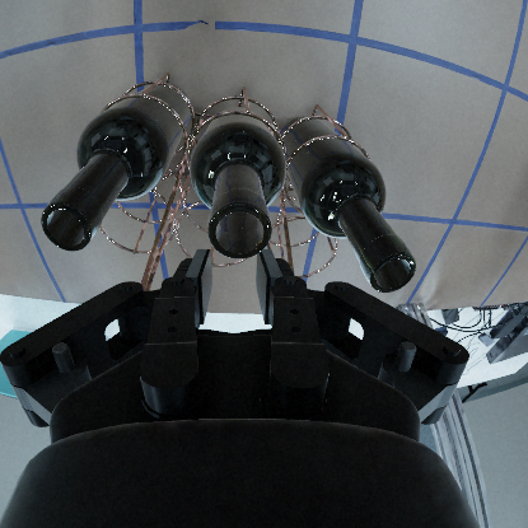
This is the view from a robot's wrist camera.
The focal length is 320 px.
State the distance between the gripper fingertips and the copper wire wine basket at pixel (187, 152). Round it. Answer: 0.15 metres
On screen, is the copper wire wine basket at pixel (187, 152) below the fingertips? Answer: no
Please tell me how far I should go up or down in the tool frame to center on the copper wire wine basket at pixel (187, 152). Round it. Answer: up by 0.05 metres
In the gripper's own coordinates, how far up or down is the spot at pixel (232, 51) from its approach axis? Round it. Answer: up by 0.17 metres
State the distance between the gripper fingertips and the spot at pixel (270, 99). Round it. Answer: 0.26 metres
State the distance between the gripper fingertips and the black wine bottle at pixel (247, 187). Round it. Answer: 0.04 metres
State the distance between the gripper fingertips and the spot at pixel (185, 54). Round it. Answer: 0.28 metres
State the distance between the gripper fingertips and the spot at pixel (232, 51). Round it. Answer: 0.27 metres
